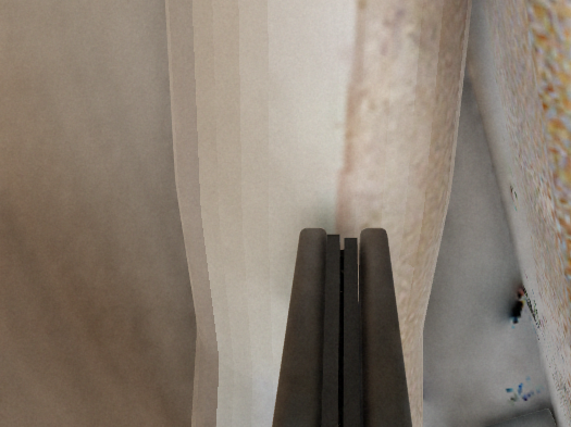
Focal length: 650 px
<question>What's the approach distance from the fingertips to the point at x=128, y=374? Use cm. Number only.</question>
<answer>3.2</answer>
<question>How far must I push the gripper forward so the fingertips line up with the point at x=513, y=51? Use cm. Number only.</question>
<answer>3.1</answer>
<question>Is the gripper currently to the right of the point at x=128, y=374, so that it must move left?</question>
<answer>Yep.</answer>
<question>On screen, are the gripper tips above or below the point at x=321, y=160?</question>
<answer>Below.</answer>
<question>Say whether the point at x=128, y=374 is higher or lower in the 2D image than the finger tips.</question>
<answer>Lower.</answer>
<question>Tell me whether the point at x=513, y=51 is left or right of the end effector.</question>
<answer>right</answer>
